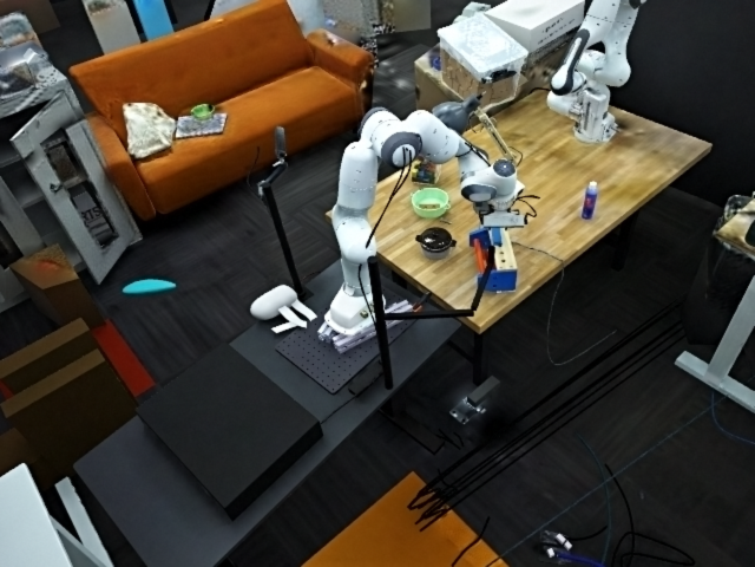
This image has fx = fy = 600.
The light green bowl at [434, 199] has a width of 0.5 feet.
Relative to the camera, the black box at [231, 428] sits at a depth of 5.8 feet.
